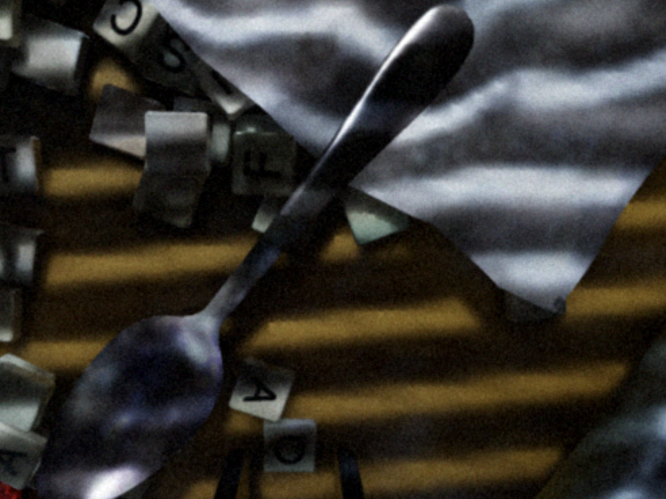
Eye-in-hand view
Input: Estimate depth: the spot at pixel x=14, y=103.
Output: approximately 0.088 m
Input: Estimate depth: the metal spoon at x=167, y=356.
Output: approximately 0.104 m
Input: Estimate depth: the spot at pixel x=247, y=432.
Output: approximately 0.113 m
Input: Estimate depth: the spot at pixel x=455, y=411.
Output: approximately 0.121 m
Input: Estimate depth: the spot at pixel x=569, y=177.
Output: approximately 0.104 m
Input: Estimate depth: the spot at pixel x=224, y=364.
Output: approximately 0.109 m
